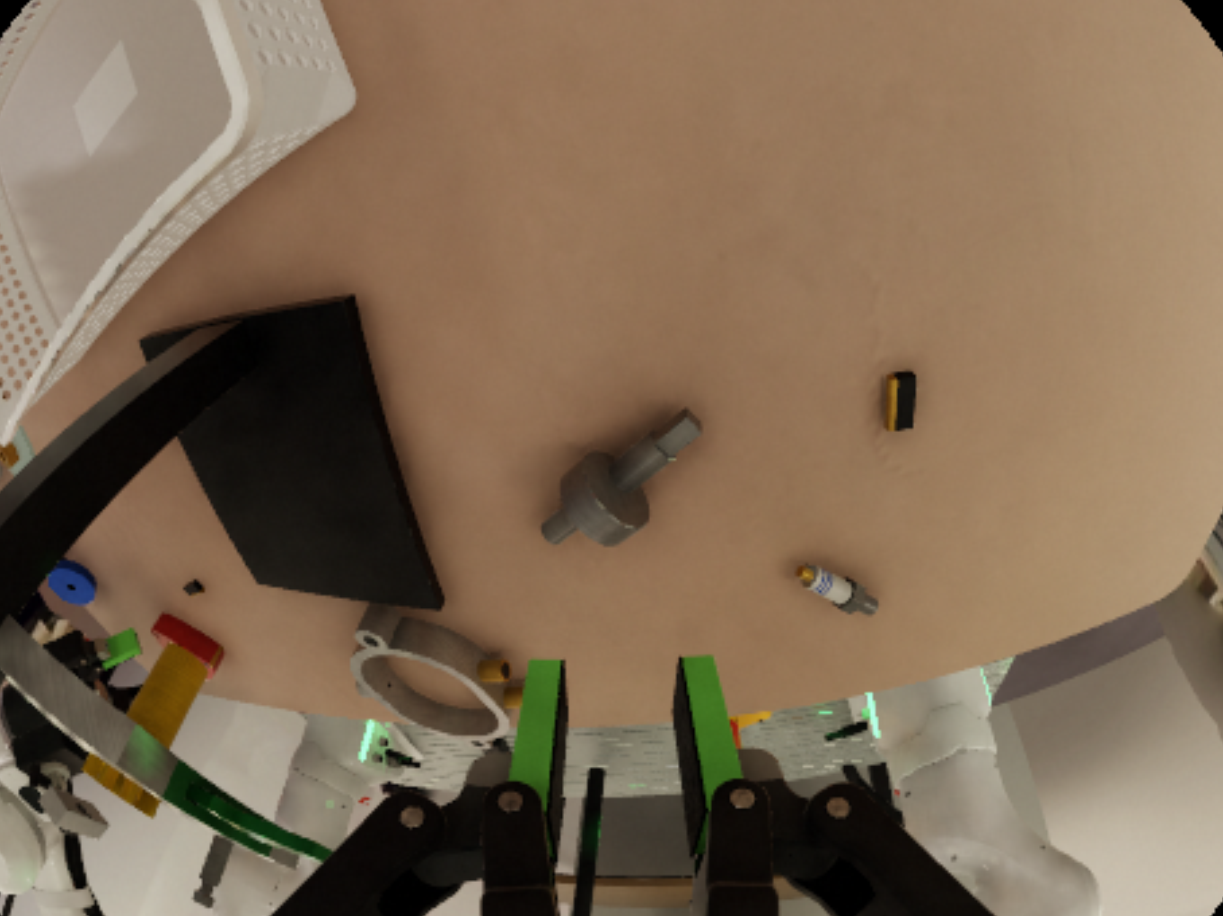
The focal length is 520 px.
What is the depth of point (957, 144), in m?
0.121
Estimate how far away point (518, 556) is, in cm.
25.4
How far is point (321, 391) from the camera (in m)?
0.191
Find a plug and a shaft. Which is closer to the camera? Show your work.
Plug: pixel (839, 591), depth ≈ 23.3 cm
Shaft: pixel (610, 486), depth ≈ 19.5 cm
Comparison: 19.5 < 23.3
Closer: shaft
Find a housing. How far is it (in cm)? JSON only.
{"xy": [408, 704], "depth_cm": 34.7}
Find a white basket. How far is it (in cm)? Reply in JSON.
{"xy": [200, 76], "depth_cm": 11.2}
